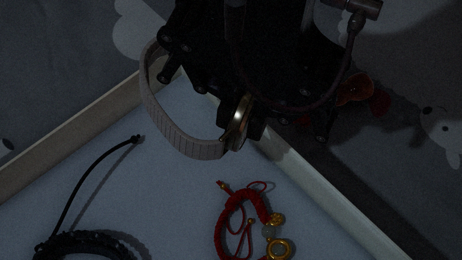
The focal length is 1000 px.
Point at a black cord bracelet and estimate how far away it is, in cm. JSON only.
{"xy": [133, 137], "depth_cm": 60.2}
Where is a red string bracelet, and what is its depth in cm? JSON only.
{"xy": [279, 249], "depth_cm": 56.2}
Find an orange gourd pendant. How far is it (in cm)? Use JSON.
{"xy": [363, 83], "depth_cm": 61.4}
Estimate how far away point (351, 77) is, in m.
0.619
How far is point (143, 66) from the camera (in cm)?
52.5
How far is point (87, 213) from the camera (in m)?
0.585
